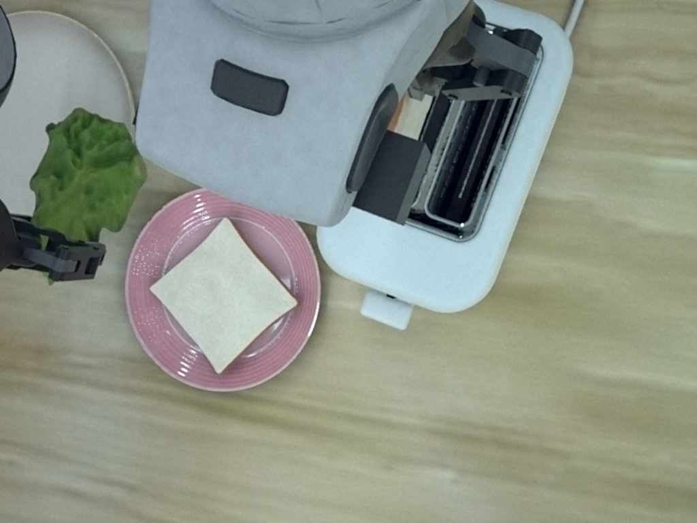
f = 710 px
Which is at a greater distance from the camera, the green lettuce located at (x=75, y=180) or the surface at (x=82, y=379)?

the surface at (x=82, y=379)

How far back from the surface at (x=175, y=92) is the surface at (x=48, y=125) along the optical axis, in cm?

approximately 44.9 centimetres

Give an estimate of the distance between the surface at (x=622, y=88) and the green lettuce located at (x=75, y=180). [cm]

approximately 48.6 centimetres

